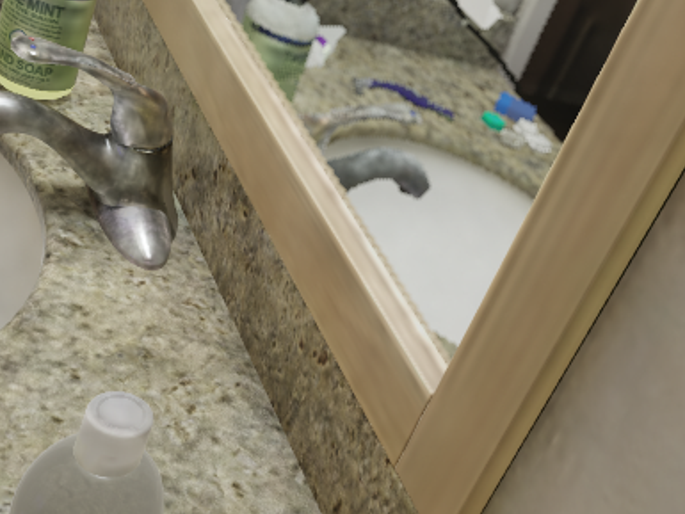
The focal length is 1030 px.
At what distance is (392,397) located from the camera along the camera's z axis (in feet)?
1.895

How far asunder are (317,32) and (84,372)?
267mm

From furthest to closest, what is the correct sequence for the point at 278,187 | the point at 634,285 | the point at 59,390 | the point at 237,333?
the point at 237,333 > the point at 278,187 > the point at 59,390 > the point at 634,285

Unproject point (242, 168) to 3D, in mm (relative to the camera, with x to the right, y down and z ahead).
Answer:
(-69, -64, 769)

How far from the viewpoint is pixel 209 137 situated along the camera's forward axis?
832 millimetres

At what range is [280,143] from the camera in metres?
0.719

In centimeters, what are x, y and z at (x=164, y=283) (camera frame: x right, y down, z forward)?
(-12.6, 2.0, 78.3)

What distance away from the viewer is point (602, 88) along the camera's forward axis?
44.2cm

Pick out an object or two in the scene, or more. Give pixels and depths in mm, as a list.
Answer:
- faucet handle [134, 121]: 791 mm

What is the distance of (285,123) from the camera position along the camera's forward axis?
735mm

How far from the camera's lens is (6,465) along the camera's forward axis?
23.67 inches

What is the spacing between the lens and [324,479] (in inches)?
25.30

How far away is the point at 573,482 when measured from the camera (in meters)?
0.467

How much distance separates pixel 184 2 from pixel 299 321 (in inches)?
13.37

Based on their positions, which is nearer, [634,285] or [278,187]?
[634,285]

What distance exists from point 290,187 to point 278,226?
30 millimetres

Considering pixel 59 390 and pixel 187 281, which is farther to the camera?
pixel 187 281

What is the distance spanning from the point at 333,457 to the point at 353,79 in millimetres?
237
